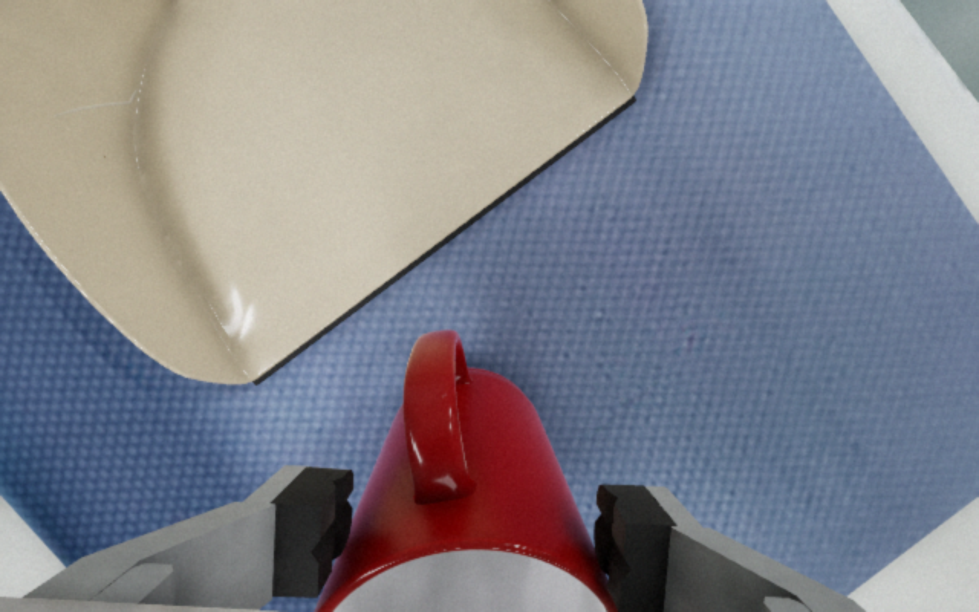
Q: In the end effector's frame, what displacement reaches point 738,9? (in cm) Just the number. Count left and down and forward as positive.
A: [-11.4, -17.3, +8.4]
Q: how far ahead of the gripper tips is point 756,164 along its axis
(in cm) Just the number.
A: 8.4
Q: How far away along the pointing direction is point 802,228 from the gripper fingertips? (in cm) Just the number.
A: 8.4
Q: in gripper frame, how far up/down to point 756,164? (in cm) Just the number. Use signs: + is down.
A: -10.6
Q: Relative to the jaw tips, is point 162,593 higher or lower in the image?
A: lower
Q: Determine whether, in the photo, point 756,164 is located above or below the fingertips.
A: above
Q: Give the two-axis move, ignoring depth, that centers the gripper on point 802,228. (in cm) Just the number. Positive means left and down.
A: [-14.6, -7.7]
